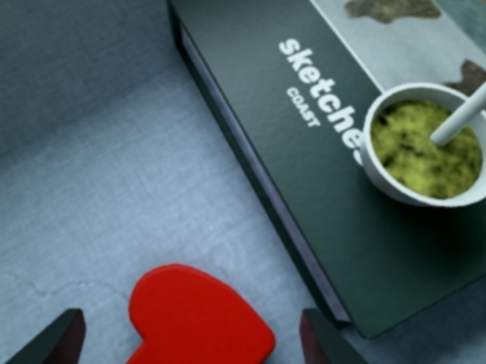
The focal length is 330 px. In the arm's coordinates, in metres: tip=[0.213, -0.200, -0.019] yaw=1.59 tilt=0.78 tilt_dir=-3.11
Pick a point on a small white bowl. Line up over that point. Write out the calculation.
Small white bowl: at (415, 156)
Where the gripper would land: (195, 317)
Error right in the picture: about 0.069 m
Error up in the picture: about 0.047 m
Picture right, in the arm's axes = (cos(yaw), sin(yaw)) = (cos(1.59), sin(1.59)) = (-0.019, 1.000)
Picture up, in the arm's axes = (-sin(yaw), cos(yaw)) = (-1.000, -0.019)
Move = error right * picture right + error up * picture up = 0.069 * (-0.019, 1.000) + 0.047 * (-1.000, -0.019) = (-0.048, 0.068) m
New position = tip + move = (0.213, -0.200) + (-0.048, 0.068) = (0.165, -0.132) m
Length of the move = sqrt((-0.048)^2 + 0.068^2) = 0.083 m
Lined up already (within 0.02 m)? 0.083 >= 0.02, so no
